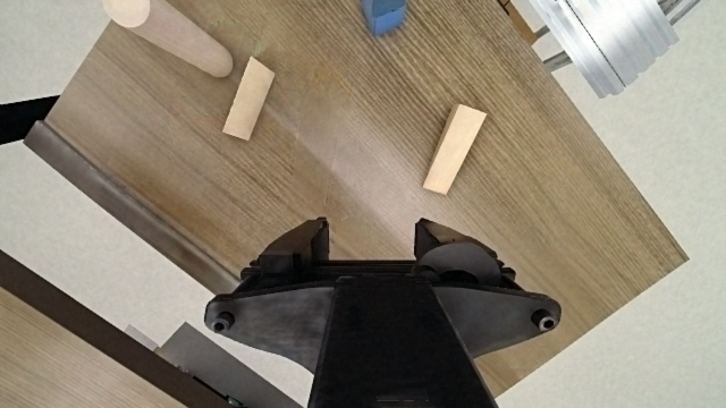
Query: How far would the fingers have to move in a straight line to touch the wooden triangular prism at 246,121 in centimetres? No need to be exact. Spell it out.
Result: nineteen centimetres
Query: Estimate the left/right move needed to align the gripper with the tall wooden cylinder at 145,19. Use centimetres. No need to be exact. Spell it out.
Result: fourteen centimetres left
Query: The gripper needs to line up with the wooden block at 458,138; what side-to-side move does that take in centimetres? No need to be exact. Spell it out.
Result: nine centimetres right
